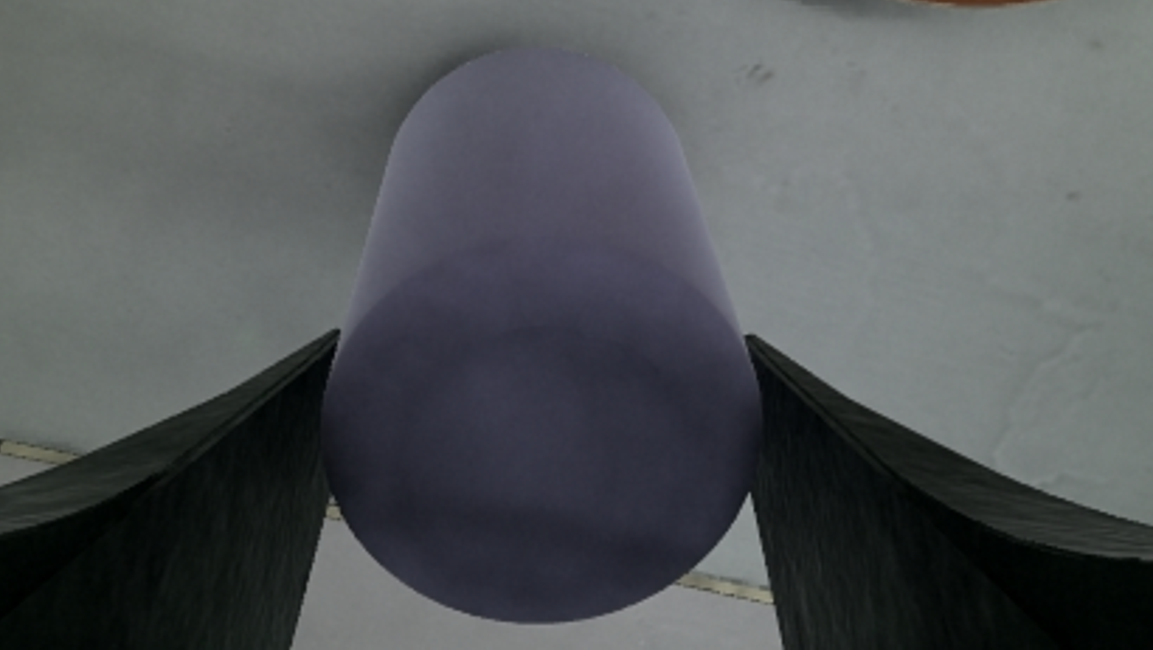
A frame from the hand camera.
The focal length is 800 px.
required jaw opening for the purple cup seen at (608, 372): 5.9cm
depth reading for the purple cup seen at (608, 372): 10.5cm
